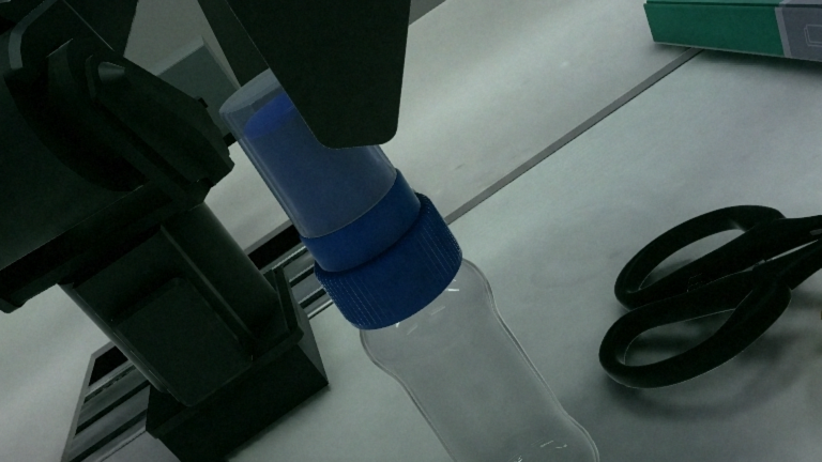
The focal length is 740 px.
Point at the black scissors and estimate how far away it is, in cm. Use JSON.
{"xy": [647, 310], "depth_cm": 19.9}
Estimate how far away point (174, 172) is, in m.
0.23
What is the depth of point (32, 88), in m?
0.20
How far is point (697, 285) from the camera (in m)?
0.19
